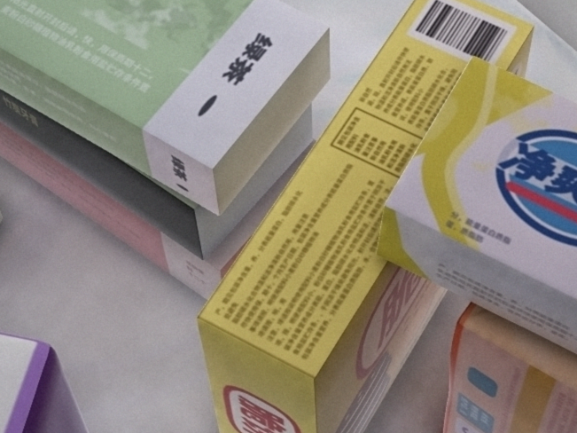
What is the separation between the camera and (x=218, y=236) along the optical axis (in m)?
0.54

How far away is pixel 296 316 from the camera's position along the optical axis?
441 mm

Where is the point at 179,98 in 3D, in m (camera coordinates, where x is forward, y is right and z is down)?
(0.493, -0.037, -0.040)

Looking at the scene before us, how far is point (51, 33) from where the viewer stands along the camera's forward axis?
509 mm

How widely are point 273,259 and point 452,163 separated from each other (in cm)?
6.5

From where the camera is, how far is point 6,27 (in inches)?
20.12

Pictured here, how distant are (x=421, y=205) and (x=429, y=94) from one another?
7.0 cm

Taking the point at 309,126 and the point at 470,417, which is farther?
the point at 309,126

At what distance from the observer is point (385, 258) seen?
1.473 feet

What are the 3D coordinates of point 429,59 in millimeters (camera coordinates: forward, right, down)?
(488, 48, -54)

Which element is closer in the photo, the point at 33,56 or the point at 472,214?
the point at 472,214

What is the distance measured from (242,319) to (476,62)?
108 mm

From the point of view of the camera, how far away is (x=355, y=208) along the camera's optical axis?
0.46 meters

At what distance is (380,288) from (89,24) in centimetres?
14.5

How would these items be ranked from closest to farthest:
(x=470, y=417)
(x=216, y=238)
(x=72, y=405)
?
(x=72, y=405)
(x=470, y=417)
(x=216, y=238)

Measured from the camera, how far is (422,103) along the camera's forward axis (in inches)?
18.87

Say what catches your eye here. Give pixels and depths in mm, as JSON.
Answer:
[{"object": "green box", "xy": [204, 75], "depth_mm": 498}]

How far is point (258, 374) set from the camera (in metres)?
0.45
